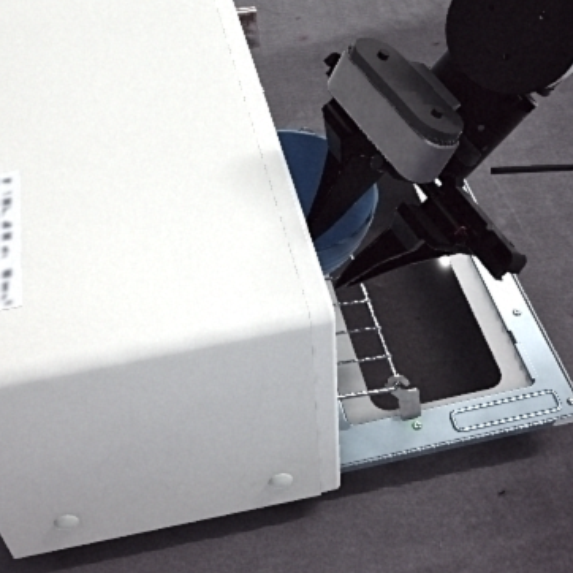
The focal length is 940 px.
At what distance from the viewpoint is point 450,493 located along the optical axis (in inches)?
24.38

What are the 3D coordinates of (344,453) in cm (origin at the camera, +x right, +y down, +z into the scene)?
(3.5, 10.2, 59.4)

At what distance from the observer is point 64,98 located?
58.0 cm

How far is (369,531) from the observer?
0.60 meters

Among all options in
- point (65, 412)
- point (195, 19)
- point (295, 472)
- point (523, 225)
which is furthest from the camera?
point (523, 225)

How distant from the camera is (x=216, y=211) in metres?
0.51

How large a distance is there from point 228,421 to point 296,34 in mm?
556

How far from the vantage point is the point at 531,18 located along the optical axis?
16.56 inches

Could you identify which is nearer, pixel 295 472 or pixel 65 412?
pixel 65 412

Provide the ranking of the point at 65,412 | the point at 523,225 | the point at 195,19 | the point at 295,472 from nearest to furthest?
the point at 65,412
the point at 295,472
the point at 195,19
the point at 523,225

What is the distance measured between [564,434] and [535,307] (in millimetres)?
106

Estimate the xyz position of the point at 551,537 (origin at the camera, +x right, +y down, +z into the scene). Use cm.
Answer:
(15.9, 15.0, 59.8)

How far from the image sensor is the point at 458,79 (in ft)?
1.63

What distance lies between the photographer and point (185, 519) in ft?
1.90

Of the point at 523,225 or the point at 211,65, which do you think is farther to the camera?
the point at 523,225

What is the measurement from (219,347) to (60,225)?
11.9cm

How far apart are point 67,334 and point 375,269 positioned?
0.639 ft

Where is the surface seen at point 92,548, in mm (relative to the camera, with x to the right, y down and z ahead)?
(-123, 165, 605)

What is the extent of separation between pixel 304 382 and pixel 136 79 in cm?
22.8

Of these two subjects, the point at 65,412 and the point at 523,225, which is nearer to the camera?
the point at 65,412

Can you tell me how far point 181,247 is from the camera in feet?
1.61

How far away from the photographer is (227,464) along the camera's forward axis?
542 mm

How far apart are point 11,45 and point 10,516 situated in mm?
308
